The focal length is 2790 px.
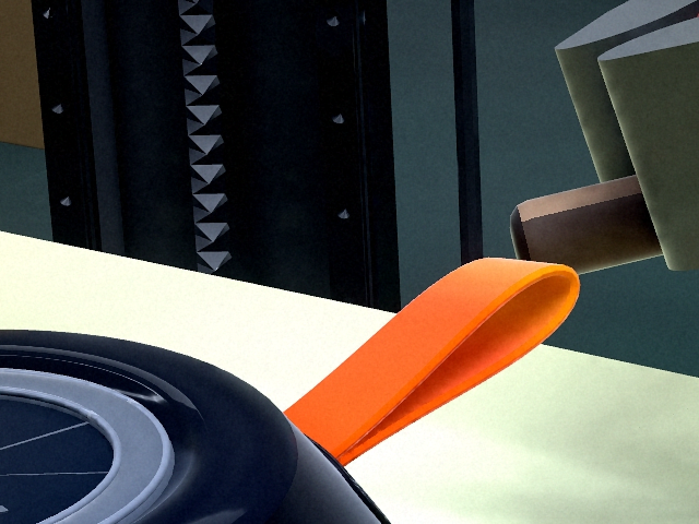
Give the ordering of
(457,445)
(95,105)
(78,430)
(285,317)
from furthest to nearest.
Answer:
(95,105) → (285,317) → (457,445) → (78,430)

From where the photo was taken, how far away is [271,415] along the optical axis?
332 mm

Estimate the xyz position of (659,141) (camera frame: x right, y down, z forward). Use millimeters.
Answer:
(51, -20, 461)

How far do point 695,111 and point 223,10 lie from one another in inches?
27.77

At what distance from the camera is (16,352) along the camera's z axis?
35.4cm

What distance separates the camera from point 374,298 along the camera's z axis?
1141 mm

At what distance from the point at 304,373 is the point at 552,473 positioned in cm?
7.6

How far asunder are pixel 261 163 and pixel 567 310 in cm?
80.3

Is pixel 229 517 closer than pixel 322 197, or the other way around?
pixel 229 517

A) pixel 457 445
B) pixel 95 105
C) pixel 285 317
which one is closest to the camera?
pixel 457 445

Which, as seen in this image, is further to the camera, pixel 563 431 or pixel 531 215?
pixel 563 431

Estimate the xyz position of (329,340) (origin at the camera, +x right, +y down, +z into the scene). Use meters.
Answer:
(-0.005, 0.017, 0.622)

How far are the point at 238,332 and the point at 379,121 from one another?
50.6 centimetres

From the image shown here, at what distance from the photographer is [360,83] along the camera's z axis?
1.109 m

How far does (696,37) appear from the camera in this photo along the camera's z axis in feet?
1.481

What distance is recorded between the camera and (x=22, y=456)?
12.91 inches

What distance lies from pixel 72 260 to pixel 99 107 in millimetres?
483

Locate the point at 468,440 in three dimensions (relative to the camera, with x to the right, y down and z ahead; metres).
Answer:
(0.024, 0.036, 0.566)

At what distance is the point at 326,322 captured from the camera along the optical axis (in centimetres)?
63.3

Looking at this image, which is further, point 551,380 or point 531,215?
point 551,380

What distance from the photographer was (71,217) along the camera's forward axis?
45.52 inches

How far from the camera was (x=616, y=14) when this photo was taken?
20.90 inches

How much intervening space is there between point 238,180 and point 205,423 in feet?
2.763
